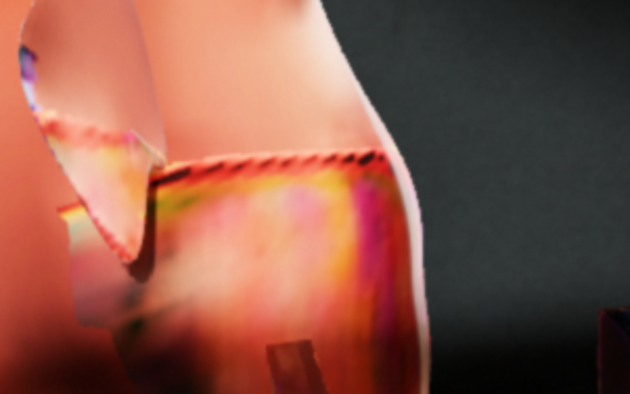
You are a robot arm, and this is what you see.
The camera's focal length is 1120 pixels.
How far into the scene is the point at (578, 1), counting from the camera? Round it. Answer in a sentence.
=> The estimated depth of the point at (578, 1) from the camera is 10 inches.
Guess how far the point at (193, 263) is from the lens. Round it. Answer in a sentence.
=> Measured from the camera, the point at (193, 263) is 7 inches away.
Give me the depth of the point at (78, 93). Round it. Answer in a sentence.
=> The estimated depth of the point at (78, 93) from the camera is 6 inches.
